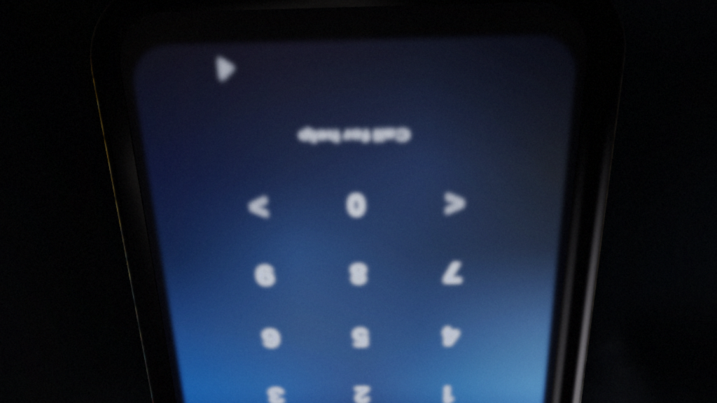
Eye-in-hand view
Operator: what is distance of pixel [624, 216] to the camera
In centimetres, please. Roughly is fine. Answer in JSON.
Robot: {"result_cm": 11}
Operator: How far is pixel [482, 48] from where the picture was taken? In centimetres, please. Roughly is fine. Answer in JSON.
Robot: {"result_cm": 9}
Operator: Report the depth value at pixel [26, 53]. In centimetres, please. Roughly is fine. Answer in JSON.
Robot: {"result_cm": 10}
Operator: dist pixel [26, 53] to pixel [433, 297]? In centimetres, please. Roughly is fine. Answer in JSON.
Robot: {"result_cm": 8}
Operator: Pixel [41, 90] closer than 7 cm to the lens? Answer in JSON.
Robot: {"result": false}
